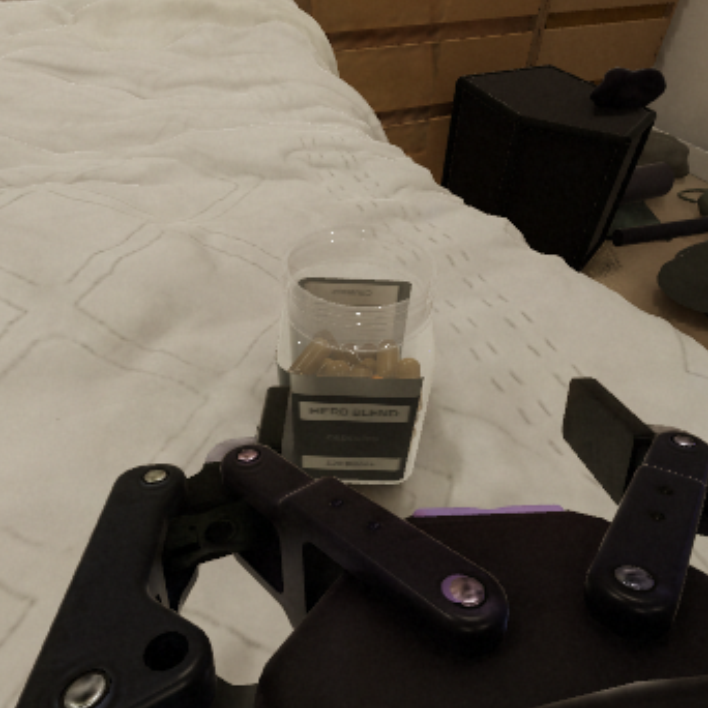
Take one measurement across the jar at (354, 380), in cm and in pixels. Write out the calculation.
Real size: about 12.2 cm
Opposite edges: (350, 481), (362, 222)
Size in the image = sqrt((362 - 350)^2 + (481 - 222)^2) = 259 px
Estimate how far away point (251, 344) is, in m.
0.305
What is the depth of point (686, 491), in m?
0.093
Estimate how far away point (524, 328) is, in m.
0.309
